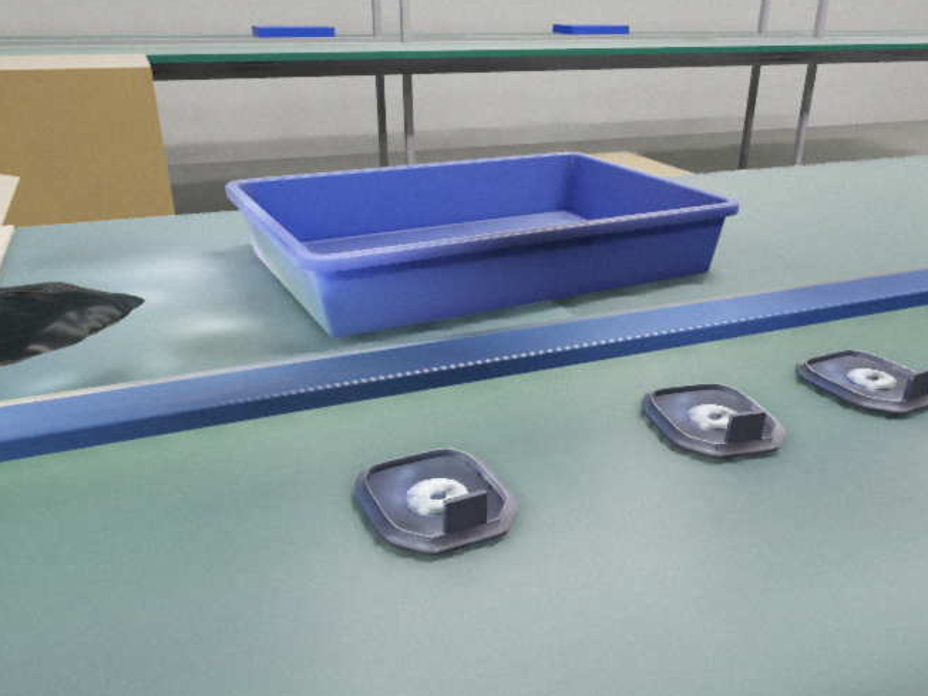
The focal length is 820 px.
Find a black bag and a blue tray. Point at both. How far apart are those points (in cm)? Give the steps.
Black bag: at (12, 323), depth: about 45.5 cm
Blue tray: at (343, 269), depth: about 46.5 cm
Gap across the image: about 18.6 cm
Depth gap = 46.5 - 45.5 = 1.0 cm
Straight-line distance = sqrt(gap across the image^2 + depth gap^2) = sqrt(18.6^2 + 1.0^2) = 18.6 cm
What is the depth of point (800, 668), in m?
0.272
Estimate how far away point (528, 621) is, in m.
0.291
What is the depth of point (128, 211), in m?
2.155
